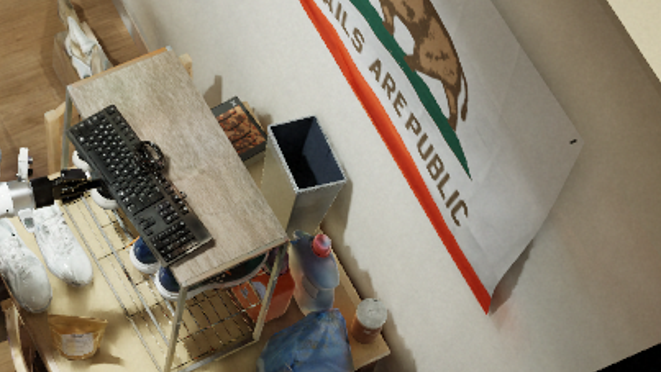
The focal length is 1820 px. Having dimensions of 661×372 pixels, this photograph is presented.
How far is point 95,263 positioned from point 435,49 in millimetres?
1362

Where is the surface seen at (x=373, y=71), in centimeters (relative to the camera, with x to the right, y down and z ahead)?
(10.5, -28.4, 448.5)

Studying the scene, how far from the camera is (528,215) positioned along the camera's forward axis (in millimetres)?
4026

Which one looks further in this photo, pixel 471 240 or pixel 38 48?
pixel 38 48

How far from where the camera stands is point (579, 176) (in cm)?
375.4

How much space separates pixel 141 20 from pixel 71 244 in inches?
54.61

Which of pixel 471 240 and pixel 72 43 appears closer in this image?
pixel 471 240

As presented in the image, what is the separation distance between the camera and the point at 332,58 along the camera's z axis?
475.5cm

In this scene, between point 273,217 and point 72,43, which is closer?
point 273,217

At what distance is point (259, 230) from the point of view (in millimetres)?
4477

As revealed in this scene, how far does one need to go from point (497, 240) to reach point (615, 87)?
763 millimetres

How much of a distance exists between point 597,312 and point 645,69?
0.706 meters

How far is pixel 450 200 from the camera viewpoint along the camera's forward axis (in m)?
4.315

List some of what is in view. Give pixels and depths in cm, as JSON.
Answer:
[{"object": "shoe rack", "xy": [184, 128], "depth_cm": 458.1}, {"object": "black keyboard", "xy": [173, 215], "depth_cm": 443.2}, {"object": "blue plastic bag", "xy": [314, 354], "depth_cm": 491.2}]

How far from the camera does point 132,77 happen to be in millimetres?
4628

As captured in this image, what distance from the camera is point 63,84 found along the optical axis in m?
6.192

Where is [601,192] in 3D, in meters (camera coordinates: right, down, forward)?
(0.551, 0.013, 3.696)

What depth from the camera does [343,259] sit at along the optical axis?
5205 millimetres
